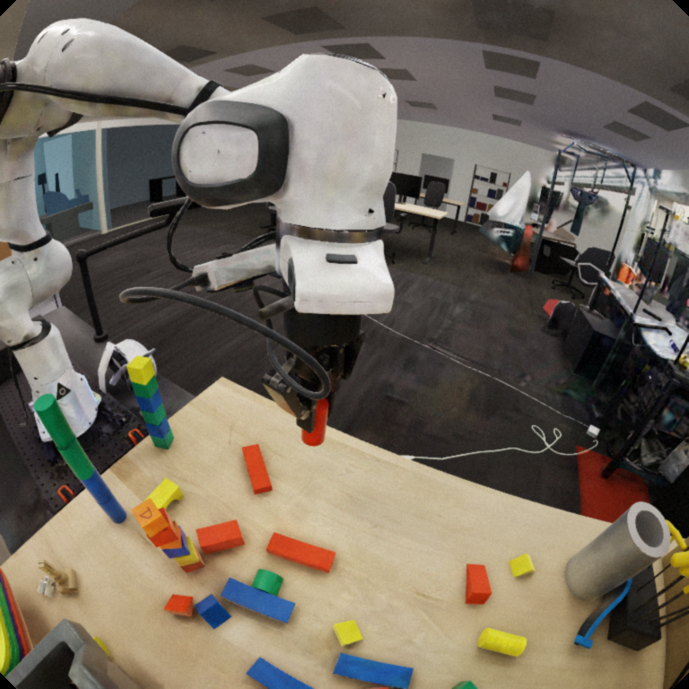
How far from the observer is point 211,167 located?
0.638 feet

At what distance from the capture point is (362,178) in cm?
20.2

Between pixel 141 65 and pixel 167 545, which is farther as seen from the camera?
pixel 167 545

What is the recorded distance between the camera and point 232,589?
0.314 metres

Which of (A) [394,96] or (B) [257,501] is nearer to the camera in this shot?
(A) [394,96]

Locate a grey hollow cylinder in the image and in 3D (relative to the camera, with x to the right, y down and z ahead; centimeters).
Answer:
(632, 531), at (36.8, 23.9, 25.3)

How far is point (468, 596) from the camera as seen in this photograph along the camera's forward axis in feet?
1.077

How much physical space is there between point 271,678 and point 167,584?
0.604 feet

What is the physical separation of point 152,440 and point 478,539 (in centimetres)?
56.4

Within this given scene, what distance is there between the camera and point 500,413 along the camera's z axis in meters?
1.975

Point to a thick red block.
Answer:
[226, 532]

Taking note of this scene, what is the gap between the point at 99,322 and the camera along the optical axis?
88.0 cm

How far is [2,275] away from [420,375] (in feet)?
7.374

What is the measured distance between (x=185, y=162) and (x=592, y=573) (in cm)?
66.6

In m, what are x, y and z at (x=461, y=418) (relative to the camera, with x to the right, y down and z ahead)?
(0.726, 0.459, 1.912)

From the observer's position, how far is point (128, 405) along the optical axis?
2.297ft

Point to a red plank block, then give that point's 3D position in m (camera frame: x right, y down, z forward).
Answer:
(284, 549), at (-0.080, 0.276, 0.377)

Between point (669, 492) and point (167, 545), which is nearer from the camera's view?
point (167, 545)

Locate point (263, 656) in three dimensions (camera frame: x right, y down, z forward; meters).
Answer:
(-0.096, 0.370, 0.255)

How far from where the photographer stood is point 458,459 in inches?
64.23
